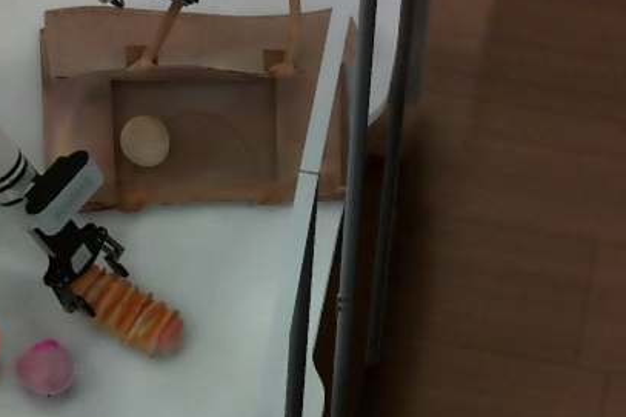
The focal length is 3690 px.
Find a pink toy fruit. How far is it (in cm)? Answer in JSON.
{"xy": [42, 363], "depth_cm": 416.6}
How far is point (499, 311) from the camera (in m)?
5.092
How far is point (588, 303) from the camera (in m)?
5.095
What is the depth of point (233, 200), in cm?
431.4
